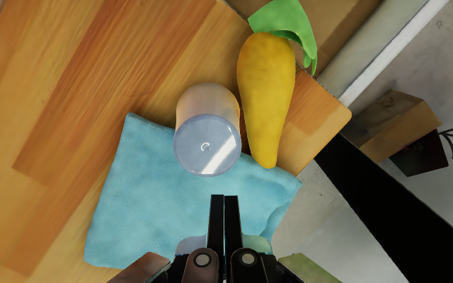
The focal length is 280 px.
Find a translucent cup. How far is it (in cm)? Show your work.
Pixel: (208, 107)
Edges: (175, 129), (239, 129)
Size in the image = 239 - 175 = 64 px
Actual size ≈ 3.6 cm
Depth = focal length · actual size / size in the image = 280 · 3.6 / 64 = 15.8 cm
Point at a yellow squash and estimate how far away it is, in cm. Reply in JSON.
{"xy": [273, 97], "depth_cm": 17.6}
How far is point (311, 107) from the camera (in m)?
0.219
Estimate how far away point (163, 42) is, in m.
0.195
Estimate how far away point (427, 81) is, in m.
0.805
